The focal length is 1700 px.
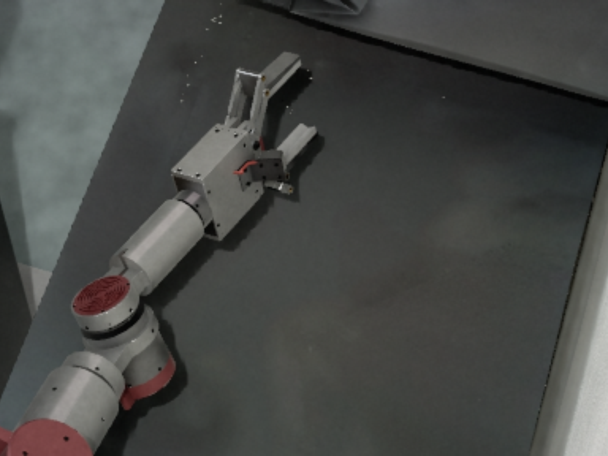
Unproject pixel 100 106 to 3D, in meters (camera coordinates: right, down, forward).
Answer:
(-0.343, -0.204, 2.865)

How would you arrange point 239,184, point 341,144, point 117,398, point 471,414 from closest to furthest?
point 117,398 < point 239,184 < point 471,414 < point 341,144

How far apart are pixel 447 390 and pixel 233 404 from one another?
0.23m

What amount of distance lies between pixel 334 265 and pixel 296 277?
4.6 centimetres

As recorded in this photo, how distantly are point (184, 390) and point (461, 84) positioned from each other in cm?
50.8

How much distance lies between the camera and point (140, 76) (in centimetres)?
202.8

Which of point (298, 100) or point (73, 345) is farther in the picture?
point (298, 100)

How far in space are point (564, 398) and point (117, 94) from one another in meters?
1.09

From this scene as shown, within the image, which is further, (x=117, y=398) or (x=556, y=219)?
(x=556, y=219)

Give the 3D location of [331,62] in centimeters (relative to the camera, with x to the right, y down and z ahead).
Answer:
(3.3, -19.9, 204.5)

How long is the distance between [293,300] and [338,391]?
0.393ft

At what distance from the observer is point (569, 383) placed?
2092 mm

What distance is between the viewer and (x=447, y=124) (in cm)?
201.1

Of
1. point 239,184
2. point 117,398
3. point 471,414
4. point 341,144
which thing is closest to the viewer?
point 117,398

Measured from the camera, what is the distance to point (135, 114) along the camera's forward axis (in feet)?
6.58

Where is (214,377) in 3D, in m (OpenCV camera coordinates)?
(-0.098, 0.164, 1.857)

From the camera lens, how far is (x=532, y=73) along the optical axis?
1.90 metres

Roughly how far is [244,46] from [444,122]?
259mm

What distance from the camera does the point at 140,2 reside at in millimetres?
2963

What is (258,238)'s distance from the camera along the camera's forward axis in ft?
6.35

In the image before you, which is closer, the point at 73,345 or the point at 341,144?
the point at 73,345

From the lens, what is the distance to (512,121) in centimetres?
201.6

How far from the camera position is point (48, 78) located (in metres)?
2.89
